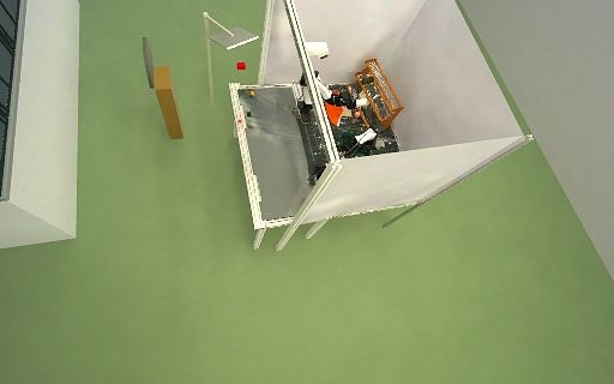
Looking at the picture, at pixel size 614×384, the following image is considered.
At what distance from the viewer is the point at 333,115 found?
8.682 feet

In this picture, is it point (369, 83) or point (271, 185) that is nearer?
point (271, 185)

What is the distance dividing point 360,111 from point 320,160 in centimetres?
61.5

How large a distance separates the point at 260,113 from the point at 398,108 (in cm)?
108.0

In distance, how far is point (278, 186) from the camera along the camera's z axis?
231.2 centimetres

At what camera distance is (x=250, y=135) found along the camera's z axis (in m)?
2.416

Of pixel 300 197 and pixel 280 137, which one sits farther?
pixel 280 137

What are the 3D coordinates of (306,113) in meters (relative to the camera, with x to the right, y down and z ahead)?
(-0.005, -0.638, 2.562)

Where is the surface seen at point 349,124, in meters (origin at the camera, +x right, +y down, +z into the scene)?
(0.360, -0.572, 2.665)

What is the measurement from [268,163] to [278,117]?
0.433 m

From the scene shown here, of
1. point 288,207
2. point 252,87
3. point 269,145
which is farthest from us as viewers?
point 252,87

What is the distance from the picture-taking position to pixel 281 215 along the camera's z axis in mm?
2235

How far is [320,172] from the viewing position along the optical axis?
2.322 metres

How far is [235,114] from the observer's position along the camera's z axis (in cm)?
246.8

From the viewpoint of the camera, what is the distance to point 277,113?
2544mm

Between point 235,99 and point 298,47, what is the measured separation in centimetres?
108.7

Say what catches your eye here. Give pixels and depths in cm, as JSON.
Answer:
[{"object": "wooden rack", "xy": [380, 108], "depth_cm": 259.5}]

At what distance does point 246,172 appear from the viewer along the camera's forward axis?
231.0cm
